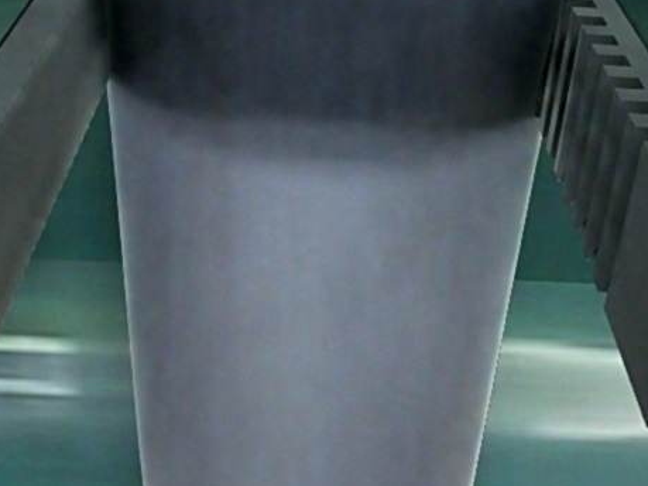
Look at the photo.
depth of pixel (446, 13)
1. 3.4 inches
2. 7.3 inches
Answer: 1
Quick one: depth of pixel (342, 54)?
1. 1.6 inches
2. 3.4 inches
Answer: 2
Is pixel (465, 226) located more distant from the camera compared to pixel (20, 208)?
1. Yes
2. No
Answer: 1
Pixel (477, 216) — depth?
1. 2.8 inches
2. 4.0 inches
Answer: 2
